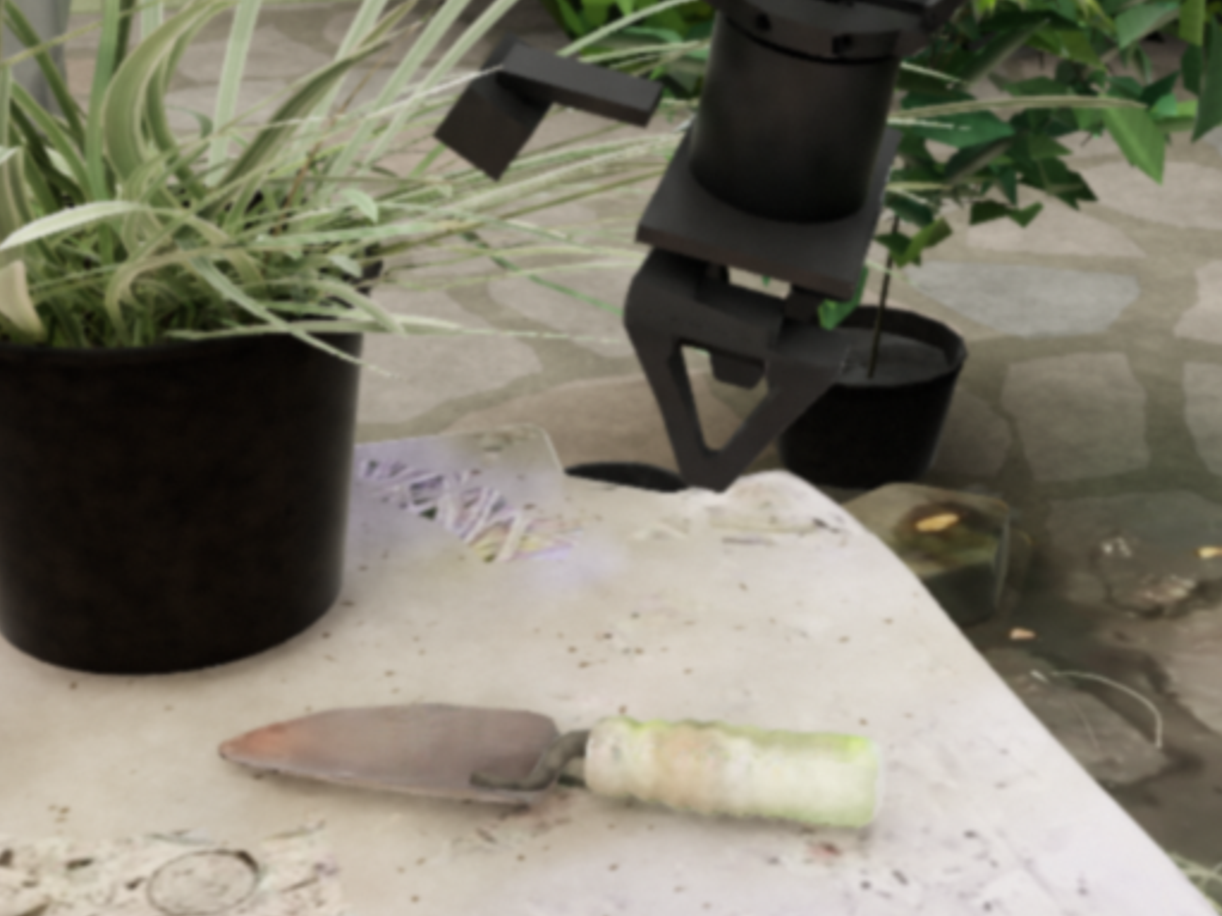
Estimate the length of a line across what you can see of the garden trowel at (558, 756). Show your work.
Real size ≈ 26.2 cm
Edges: (244, 733), (884, 781)
Size in pixels = sqrt((884 - 244)^2 + (781 - 733)^2) = 642 px
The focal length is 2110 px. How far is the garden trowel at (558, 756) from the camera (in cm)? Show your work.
Distance = focal length * real size / size in pixels = 2110 * 26.2 / 642 = 86.1 cm
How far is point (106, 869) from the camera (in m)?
0.77
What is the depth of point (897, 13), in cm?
61.1
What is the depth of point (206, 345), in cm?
80.8
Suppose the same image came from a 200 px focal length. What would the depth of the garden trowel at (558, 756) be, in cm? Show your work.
Distance = focal length * real size / size in pixels = 200 * 26.2 / 642 = 8.2 cm
